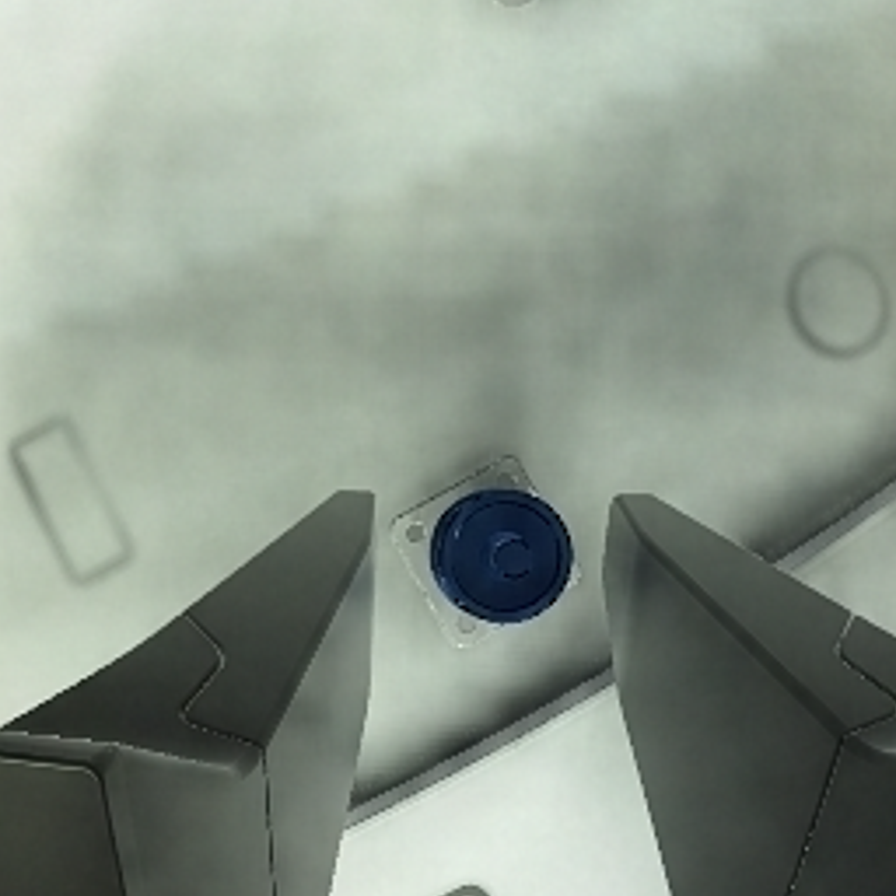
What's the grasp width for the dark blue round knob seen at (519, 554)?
~1.4 centimeters.
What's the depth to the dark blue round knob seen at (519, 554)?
~9.4 centimeters.
